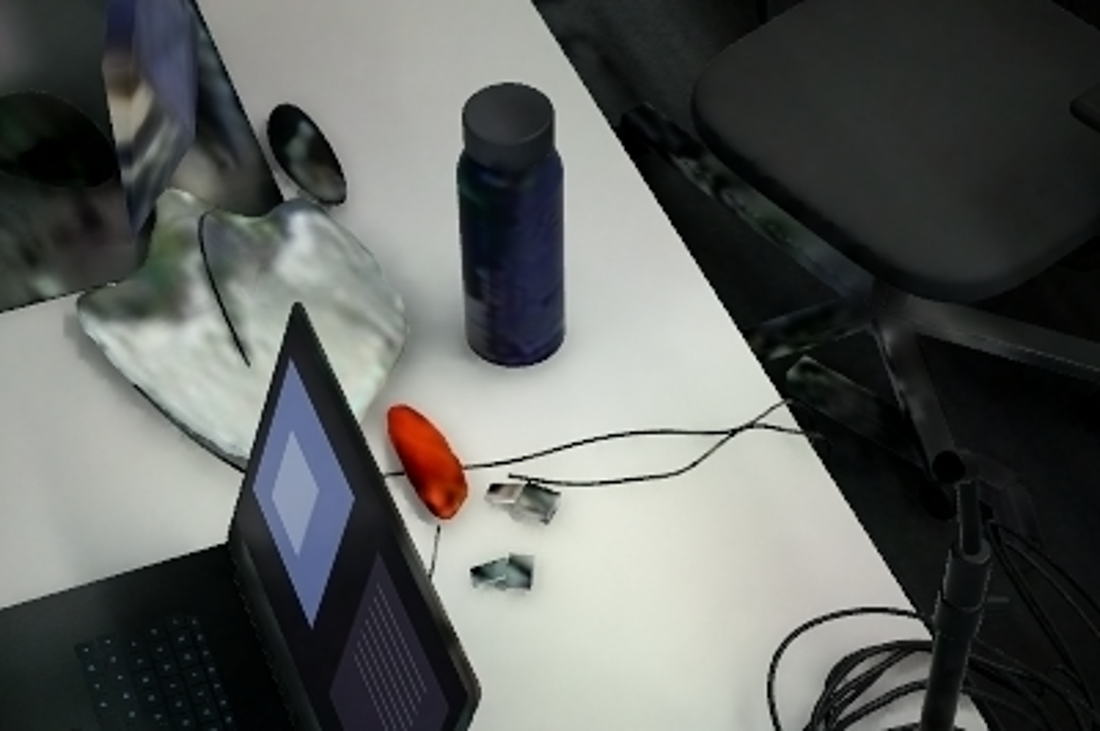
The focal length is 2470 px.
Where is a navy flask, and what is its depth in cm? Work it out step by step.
Pixel: (532, 322)
Opposite edges: (459, 226), (563, 224)
Apparent span = √((563 - 459)² + (226 - 224)²) = 104 px
Actual span ≈ 9.0 cm
Depth = focal length · actual span / apparent span = 2470 · 9.0 / 104 = 213.8 cm
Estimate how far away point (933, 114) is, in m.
2.876
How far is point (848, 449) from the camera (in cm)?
315.5
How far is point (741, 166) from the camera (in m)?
2.879
